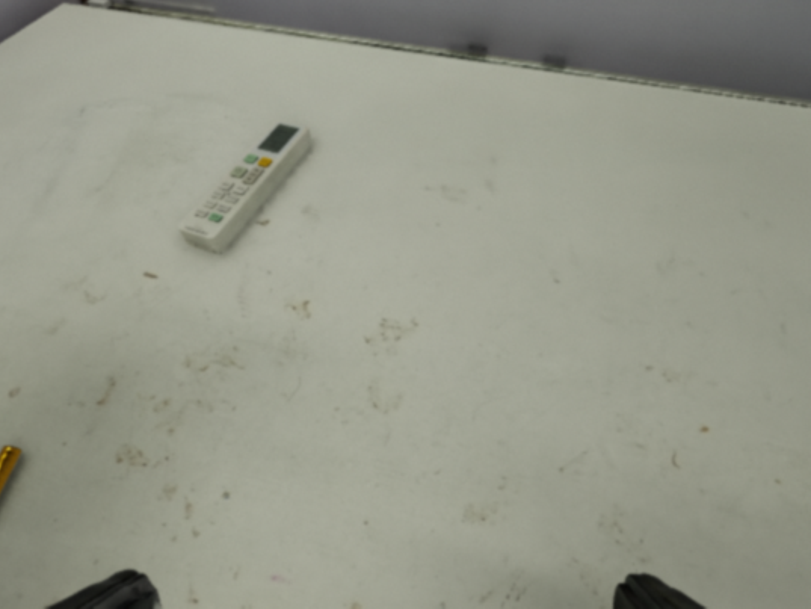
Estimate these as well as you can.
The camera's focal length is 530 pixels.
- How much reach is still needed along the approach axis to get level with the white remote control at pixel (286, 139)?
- 40.7cm.
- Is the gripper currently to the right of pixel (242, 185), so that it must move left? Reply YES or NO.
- YES.
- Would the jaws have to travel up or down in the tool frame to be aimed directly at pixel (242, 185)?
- Down.
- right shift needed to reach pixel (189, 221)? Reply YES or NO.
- NO.
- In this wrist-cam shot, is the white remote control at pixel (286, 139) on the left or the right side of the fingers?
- Left.
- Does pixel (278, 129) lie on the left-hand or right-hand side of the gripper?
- Left.
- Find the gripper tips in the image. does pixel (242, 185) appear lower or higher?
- Higher.
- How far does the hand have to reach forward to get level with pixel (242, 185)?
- 35.1cm.
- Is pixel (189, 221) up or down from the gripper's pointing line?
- Down.
